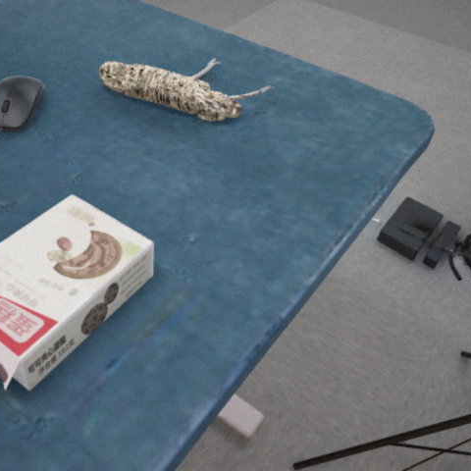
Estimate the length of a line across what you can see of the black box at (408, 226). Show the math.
Actual span ≈ 12.4 cm
Edge pixels: (392, 215), (427, 240)
Span in the image = √((427 - 392)² + (240 - 215)²) = 43 px
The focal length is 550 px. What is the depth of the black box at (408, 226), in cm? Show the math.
Depth = focal length × actual span / span in the image = 550 × 12.4 / 43 = 158.6 cm
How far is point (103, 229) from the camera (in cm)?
48.6
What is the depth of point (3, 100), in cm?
66.1
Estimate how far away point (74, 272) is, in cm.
44.9
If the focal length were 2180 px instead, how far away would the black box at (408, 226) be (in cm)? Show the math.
Depth = focal length × actual span / span in the image = 2180 × 12.4 / 43 = 628.7 cm
